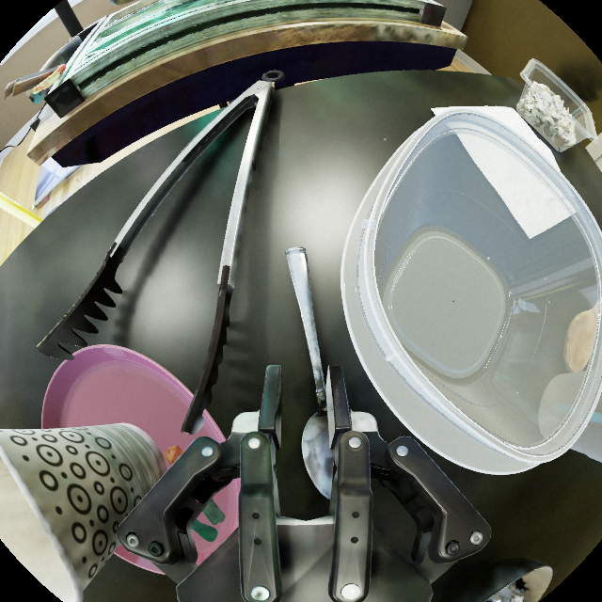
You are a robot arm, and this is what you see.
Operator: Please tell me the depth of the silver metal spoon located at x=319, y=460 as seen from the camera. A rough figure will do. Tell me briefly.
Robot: Maybe 0.14 m.
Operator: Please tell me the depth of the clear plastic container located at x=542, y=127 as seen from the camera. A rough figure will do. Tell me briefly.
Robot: Maybe 0.20 m.
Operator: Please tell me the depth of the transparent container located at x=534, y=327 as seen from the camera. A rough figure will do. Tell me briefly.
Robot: Maybe 0.13 m.
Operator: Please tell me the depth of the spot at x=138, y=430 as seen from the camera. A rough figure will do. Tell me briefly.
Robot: Maybe 0.14 m.
